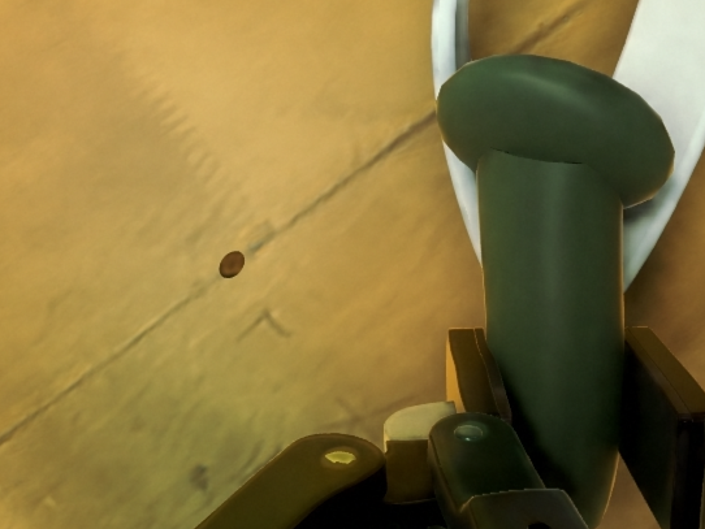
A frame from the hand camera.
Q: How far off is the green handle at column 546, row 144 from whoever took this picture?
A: approximately 5.5in
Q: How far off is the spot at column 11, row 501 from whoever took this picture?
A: approximately 7.6in
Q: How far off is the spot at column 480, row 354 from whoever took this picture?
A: approximately 6.0in
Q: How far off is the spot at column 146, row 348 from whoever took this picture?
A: approximately 7.6in
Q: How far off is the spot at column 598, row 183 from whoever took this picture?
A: approximately 5.6in
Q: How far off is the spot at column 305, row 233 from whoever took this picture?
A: approximately 7.6in
